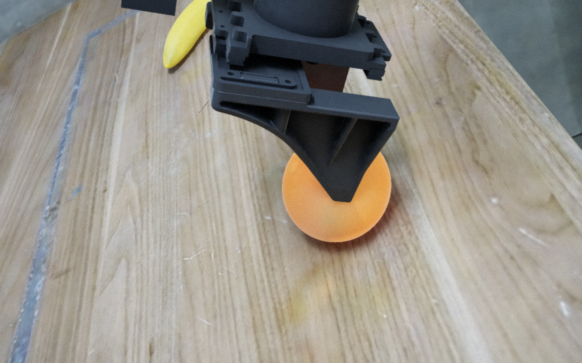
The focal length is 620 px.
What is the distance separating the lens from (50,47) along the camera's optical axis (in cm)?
106.1

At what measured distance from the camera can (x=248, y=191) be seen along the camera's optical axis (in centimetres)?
53.6

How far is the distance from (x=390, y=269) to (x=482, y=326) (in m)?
0.076

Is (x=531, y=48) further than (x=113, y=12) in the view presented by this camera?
Yes

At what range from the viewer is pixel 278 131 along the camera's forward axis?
33.4 cm

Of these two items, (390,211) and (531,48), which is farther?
(531,48)

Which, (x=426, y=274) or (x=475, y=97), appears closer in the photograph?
(x=426, y=274)

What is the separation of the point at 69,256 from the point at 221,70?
1.164 feet

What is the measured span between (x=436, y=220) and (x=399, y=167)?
0.216 ft

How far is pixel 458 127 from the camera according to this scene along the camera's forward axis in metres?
0.471

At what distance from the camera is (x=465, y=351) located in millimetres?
346

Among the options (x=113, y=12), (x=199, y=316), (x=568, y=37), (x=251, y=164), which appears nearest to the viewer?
(x=199, y=316)

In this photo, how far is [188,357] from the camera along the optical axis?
43.8 cm

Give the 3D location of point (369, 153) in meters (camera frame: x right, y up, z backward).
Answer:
(0.045, 0.016, -0.362)

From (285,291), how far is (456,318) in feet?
0.411

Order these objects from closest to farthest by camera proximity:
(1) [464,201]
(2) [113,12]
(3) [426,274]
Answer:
(3) [426,274] → (1) [464,201] → (2) [113,12]

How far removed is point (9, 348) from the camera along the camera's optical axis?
539 mm

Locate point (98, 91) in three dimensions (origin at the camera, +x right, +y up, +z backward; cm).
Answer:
(-25.9, 12.2, -83.7)

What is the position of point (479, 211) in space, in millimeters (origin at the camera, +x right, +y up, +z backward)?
(124, -20, -408)

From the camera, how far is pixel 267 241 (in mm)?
482

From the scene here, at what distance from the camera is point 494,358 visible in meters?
0.336

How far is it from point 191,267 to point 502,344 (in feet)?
0.838

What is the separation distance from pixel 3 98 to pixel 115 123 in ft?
1.169
